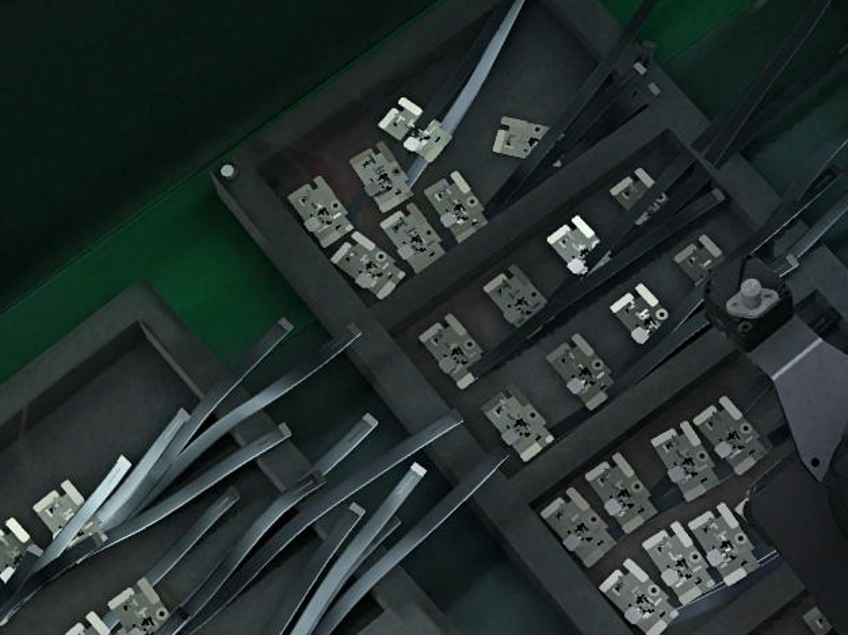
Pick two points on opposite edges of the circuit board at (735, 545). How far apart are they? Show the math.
True size ≈ 3.1 cm
Opposite edges: (717, 518), (752, 571)
Size in pixels = √((752 - 717)² + (571 - 518)²) = 64 px
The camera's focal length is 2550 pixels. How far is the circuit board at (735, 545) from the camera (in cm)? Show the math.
Distance = focal length · true size / size in pixels = 2550 · 3.1 / 64 = 123.5 cm
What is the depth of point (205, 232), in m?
1.358
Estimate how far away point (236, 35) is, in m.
1.408
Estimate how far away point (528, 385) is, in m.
1.281
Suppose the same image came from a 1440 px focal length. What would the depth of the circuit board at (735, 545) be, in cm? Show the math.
Distance = focal length · true size / size in pixels = 1440 · 3.1 / 64 = 69.8 cm
